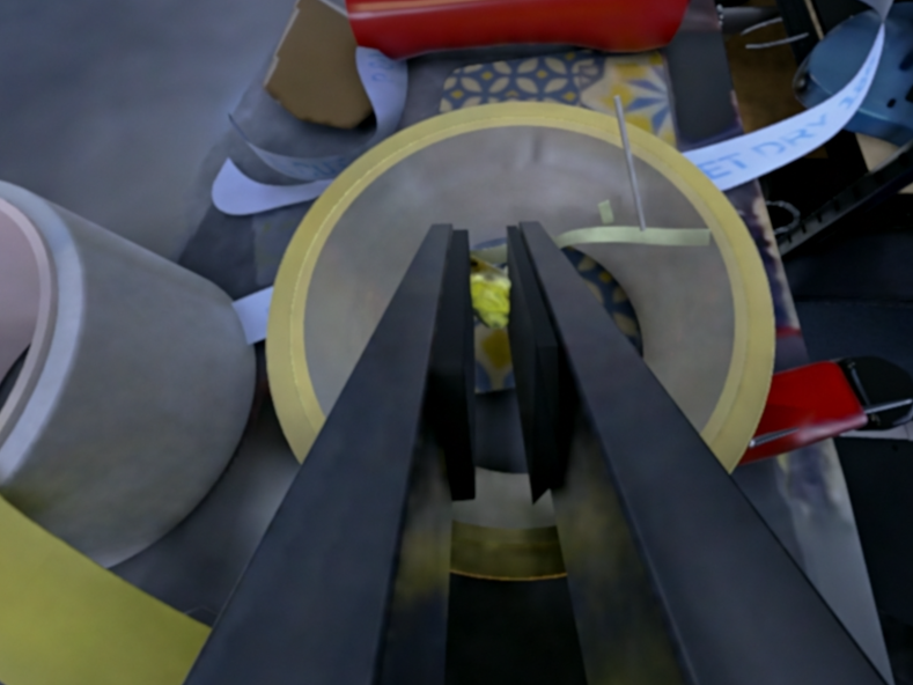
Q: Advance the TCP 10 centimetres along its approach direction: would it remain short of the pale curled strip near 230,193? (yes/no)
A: no
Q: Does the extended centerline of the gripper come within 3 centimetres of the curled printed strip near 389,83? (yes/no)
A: no
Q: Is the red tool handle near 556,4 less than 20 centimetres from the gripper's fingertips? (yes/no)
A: yes
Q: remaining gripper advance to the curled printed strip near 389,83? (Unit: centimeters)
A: 10.7 centimetres
